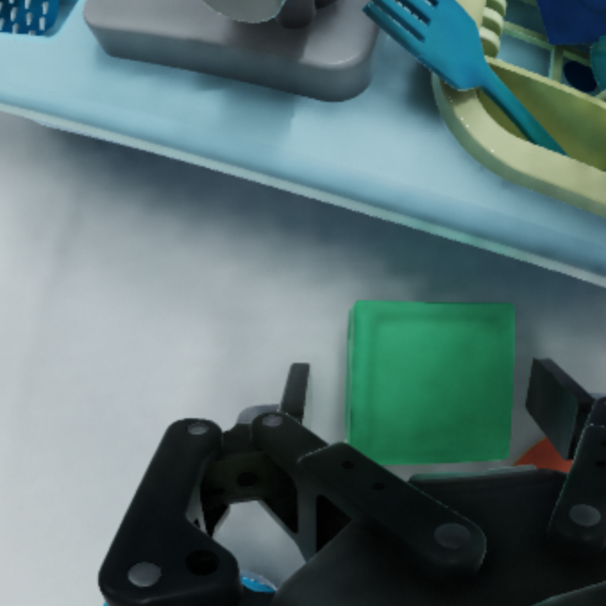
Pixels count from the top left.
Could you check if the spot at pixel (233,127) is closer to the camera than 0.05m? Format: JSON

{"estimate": false}

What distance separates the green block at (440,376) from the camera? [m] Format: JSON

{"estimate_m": 0.142}

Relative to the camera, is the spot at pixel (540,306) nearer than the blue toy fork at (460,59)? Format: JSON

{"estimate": false}

